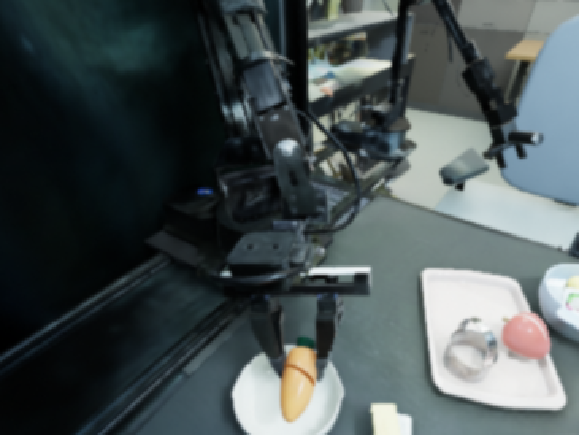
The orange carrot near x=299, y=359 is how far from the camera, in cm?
approx. 32.6 cm

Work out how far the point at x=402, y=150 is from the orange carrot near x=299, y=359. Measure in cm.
approx. 70.8 cm

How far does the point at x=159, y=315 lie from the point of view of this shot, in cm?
approx. 50.0 cm

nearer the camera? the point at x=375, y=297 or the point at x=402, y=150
the point at x=375, y=297

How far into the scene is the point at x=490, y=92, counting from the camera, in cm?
approx. 71.5 cm

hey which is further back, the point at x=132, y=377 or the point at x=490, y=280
the point at x=490, y=280

